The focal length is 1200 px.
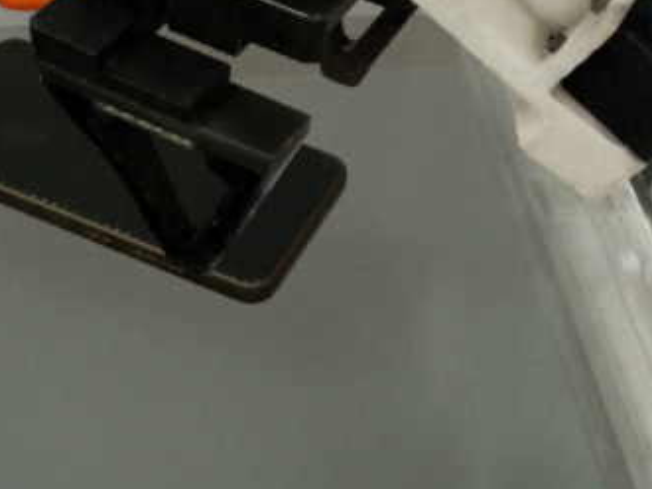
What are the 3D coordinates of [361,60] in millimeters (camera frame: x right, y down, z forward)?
(12, -60, 388)

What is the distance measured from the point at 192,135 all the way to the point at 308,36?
3.5cm

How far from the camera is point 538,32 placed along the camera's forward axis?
0.933ft

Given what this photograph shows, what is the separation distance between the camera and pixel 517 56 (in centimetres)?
27.7

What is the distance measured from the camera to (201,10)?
27.0 centimetres

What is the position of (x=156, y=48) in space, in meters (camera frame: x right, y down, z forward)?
(-0.039, -0.045, 0.279)

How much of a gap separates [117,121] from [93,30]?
0.032 meters

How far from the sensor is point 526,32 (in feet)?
0.925

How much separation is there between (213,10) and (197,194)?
0.177 meters

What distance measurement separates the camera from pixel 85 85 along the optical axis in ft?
0.911

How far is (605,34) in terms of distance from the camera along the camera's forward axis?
26.1cm

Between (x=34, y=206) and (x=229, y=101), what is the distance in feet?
0.584

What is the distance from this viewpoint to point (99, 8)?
0.280 m

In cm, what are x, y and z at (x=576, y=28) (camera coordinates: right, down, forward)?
(5.9, -5.1, 27.8)

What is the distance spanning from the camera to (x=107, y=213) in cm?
43.0

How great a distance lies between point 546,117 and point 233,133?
0.246 ft

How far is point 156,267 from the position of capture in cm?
42.6

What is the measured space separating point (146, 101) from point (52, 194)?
0.175 meters
